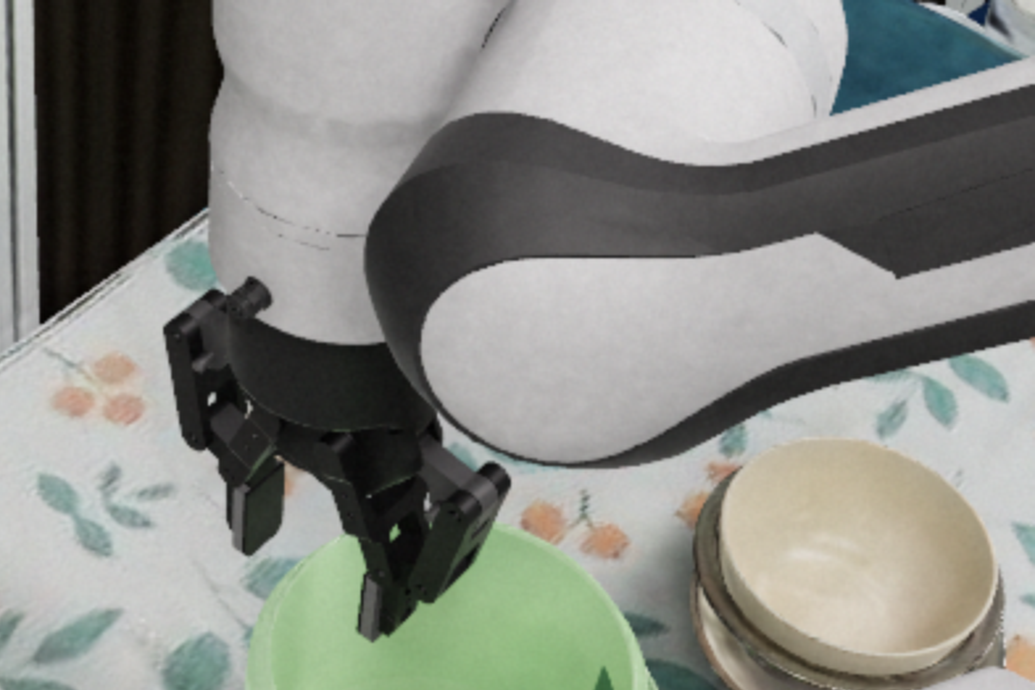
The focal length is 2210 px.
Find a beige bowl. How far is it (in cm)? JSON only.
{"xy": [836, 551], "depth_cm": 98.4}
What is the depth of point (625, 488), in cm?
102.0
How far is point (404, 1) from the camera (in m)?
0.587
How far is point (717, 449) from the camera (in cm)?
104.2
